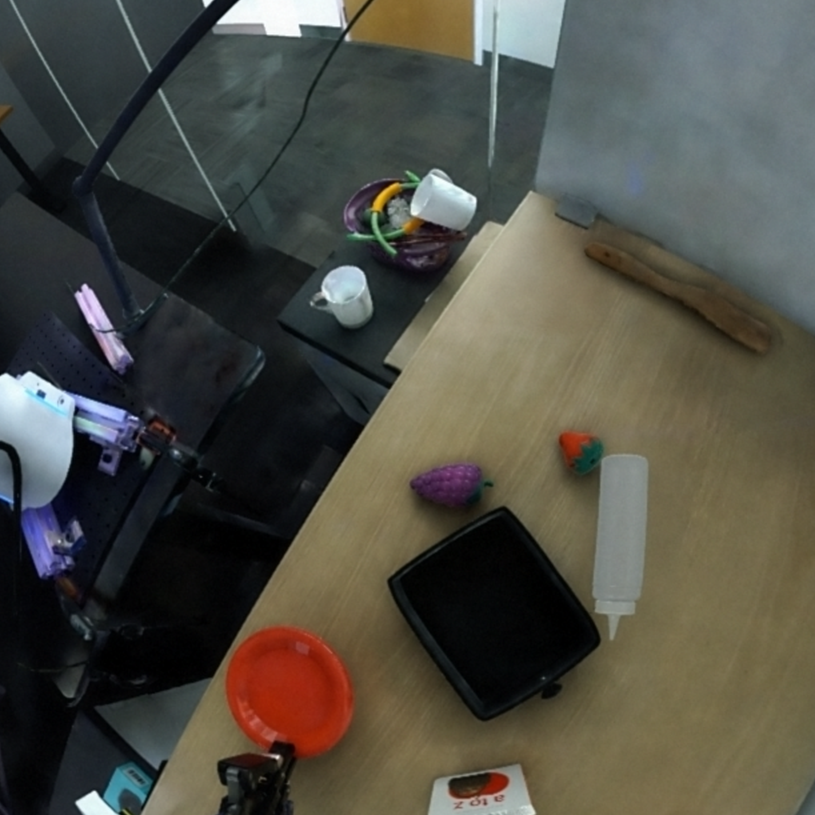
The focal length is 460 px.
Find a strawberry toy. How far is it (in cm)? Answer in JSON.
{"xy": [579, 456], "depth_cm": 46.0}
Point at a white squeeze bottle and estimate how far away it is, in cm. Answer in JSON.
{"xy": [615, 519], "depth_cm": 42.7}
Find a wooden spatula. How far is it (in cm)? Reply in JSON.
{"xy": [746, 327], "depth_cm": 56.0}
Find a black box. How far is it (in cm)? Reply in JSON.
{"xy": [500, 638], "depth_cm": 41.4}
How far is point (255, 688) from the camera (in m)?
0.346
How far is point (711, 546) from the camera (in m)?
0.457
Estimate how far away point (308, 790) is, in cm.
34.3
